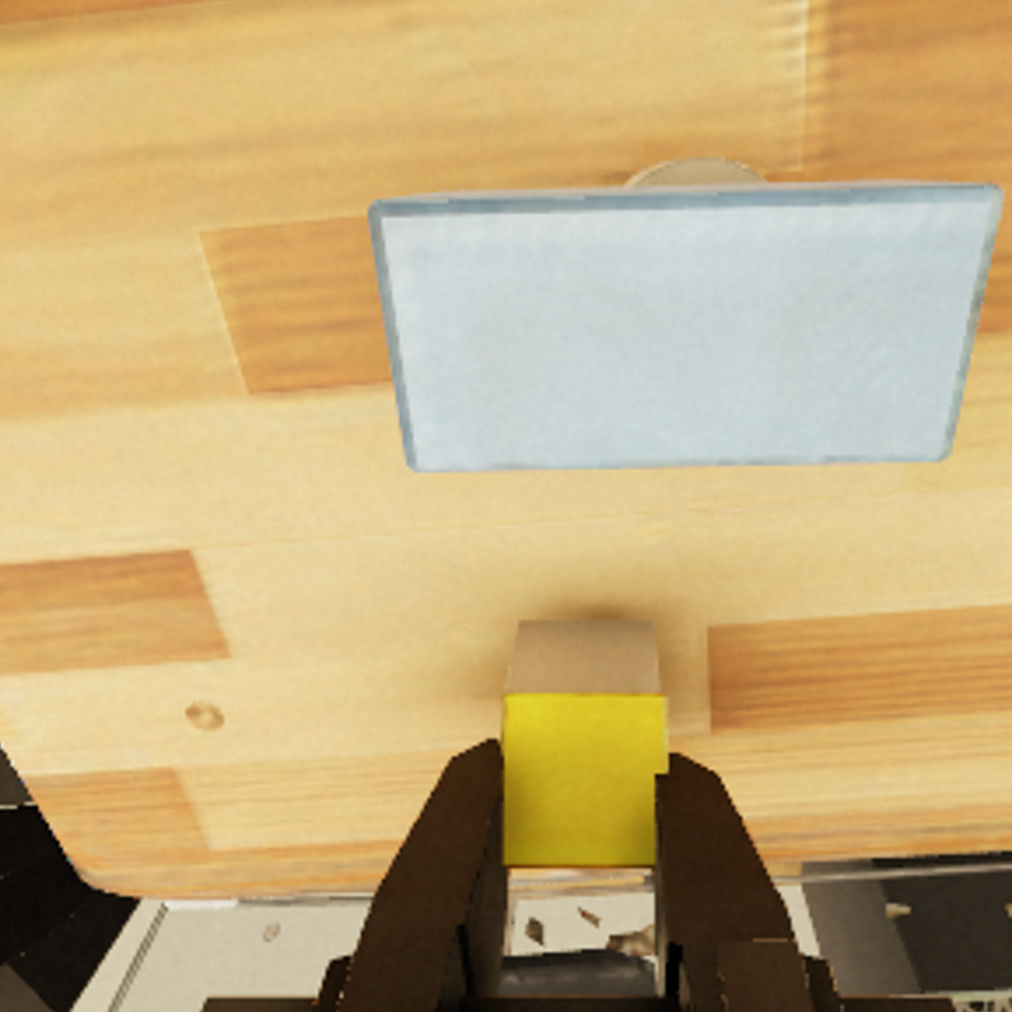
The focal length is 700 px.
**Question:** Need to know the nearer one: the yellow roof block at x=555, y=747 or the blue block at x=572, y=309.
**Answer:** The blue block.

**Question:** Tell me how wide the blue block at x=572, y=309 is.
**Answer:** 28 mm.

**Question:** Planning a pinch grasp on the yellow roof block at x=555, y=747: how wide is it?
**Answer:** 26 mm.

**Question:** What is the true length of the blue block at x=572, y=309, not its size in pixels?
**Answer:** 59 mm.

